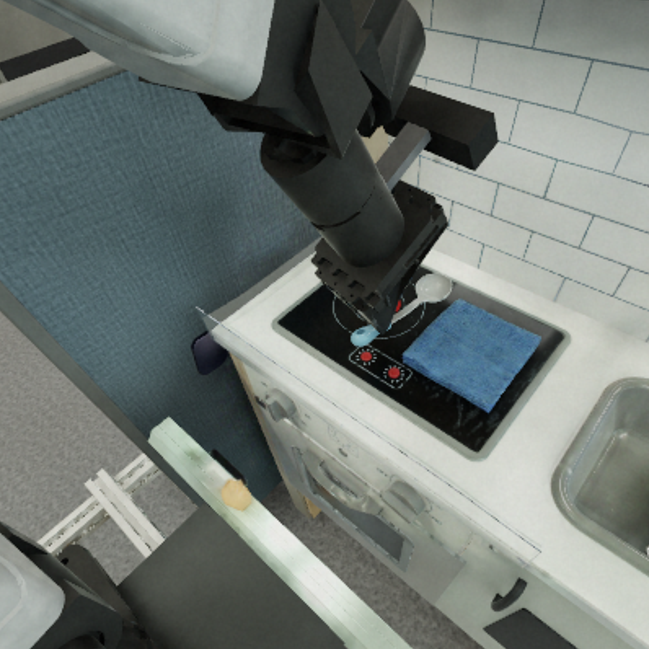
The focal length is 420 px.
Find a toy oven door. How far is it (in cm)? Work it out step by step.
Pixel: (370, 529)
Endpoints: (266, 426), (449, 583)
Size in pixels = sqrt((449 - 266)^2 + (583 - 426)^2) = 241 px
Real size ≈ 33.5 cm
Distance from the camera = focal length * real size / size in pixels = 420 * 33.5 / 241 = 58.4 cm
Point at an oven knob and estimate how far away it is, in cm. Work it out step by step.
Pixel: (395, 499)
Endpoints: (388, 486), (420, 514)
Size in pixels = sqrt((420 - 388)^2 + (514 - 486)^2) = 43 px
Real size ≈ 4.1 cm
Distance from the camera = focal length * real size / size in pixels = 420 * 4.1 / 43 = 40.0 cm
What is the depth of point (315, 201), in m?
0.254
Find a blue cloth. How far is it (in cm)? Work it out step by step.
Pixel: (473, 353)
Endpoints: (429, 324), (515, 375)
Size in pixels = sqrt((515 - 429)^2 + (375 - 324)^2) = 100 px
Real size ≈ 10.3 cm
Distance from the camera = focal length * real size / size in pixels = 420 * 10.3 / 100 = 43.3 cm
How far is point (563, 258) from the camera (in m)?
0.443
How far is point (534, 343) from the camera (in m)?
0.437
